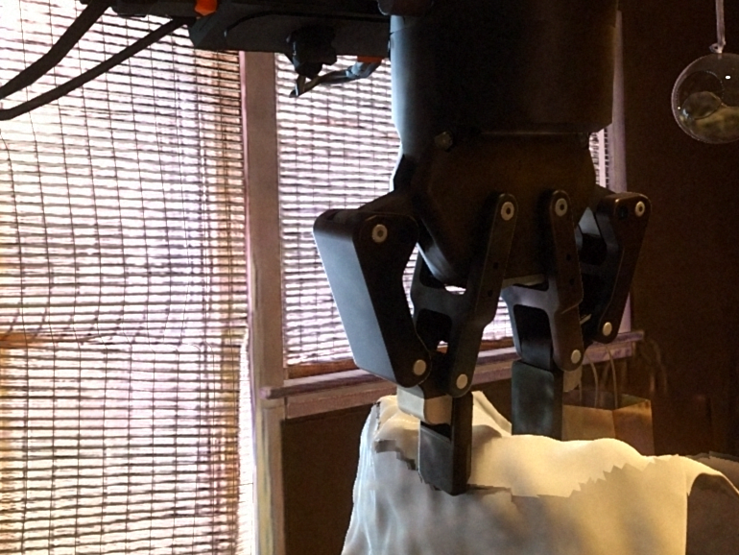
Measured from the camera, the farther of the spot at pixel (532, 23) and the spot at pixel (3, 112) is the spot at pixel (3, 112).
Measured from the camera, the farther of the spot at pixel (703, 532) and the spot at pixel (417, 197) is the spot at pixel (703, 532).
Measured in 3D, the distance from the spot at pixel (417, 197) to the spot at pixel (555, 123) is 5 cm.
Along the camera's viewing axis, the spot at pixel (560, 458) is 28 cm out.
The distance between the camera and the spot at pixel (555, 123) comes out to 25 cm.
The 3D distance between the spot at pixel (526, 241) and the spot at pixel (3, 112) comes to 19 cm.
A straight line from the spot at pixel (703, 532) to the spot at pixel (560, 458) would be 9 cm long.
